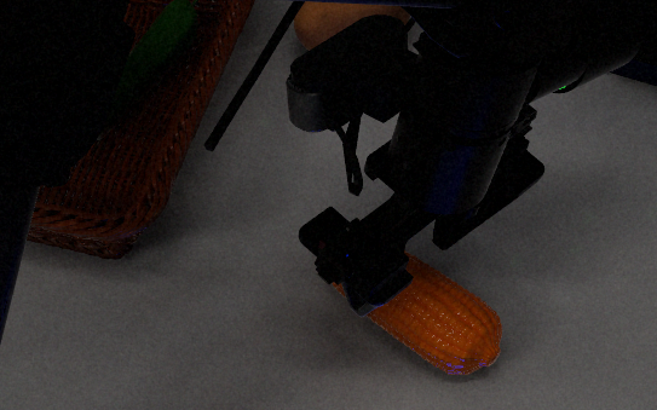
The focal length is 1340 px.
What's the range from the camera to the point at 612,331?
0.821 m
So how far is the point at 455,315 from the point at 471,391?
0.053 m
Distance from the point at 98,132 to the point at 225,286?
0.387 m
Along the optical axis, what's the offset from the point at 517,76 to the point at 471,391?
0.166 m
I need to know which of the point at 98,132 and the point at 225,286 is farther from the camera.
the point at 225,286
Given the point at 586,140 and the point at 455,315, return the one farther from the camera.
the point at 586,140
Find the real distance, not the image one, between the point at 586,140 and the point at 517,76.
0.327 m
